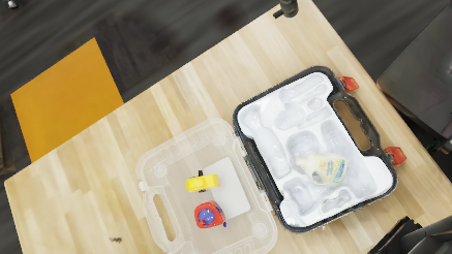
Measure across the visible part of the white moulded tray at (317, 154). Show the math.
Physical size ≈ 26.3 cm
Edges: (284, 85), (343, 209)
Size in the image = √((343 - 284)² + (209 - 85)²) = 137 px
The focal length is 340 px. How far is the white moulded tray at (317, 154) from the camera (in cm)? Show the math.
Depth = focal length · physical size / size in the image = 340 · 26.3 / 137 = 65.3 cm
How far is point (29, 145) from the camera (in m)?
1.81
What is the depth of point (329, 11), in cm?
151.0
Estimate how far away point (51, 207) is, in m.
0.84
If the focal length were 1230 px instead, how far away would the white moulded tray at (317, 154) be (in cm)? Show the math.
Depth = focal length · physical size / size in the image = 1230 · 26.3 / 137 = 236.1 cm
